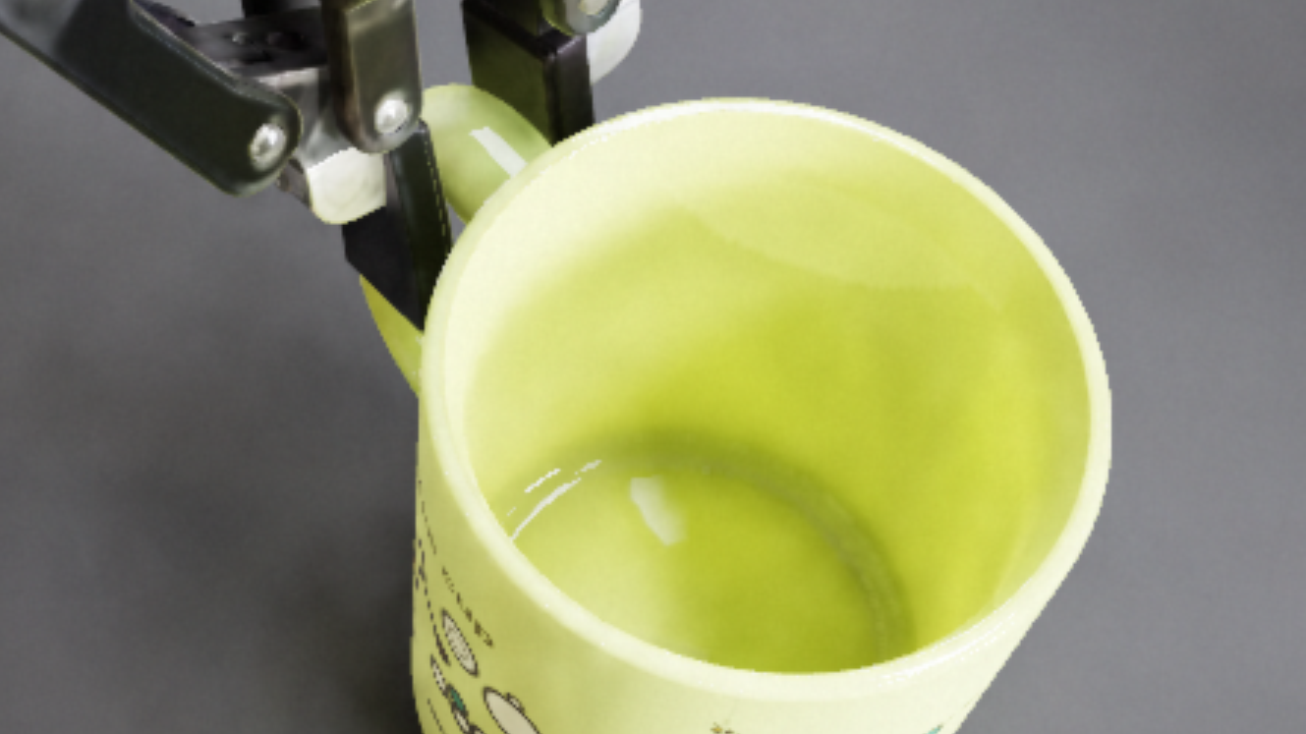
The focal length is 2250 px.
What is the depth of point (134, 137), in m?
0.433
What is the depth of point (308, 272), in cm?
41.4
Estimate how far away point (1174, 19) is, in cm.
44.5
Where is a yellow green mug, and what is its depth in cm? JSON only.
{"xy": [658, 449], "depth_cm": 37.2}
